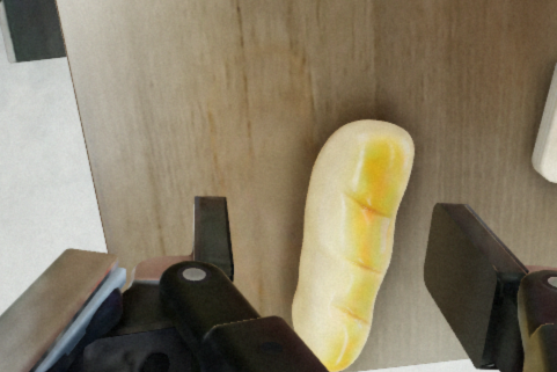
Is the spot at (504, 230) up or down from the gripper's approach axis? Move the gripper down.
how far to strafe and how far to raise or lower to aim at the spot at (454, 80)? Move 0.060m to the right and 0.016m up.
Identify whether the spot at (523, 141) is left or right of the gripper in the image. Right, that's it.
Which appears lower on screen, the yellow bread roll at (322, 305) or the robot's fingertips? The yellow bread roll at (322, 305) is lower in the photo.
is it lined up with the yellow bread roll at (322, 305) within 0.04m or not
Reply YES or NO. NO.
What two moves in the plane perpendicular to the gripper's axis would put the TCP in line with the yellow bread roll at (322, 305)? It's 0.016m to the right and 0.062m down.
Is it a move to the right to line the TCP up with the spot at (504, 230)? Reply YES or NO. YES.
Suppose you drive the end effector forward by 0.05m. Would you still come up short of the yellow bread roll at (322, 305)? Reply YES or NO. YES.
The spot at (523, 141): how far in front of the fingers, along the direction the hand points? It's 0.091m.
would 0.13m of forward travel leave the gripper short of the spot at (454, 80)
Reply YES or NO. NO.
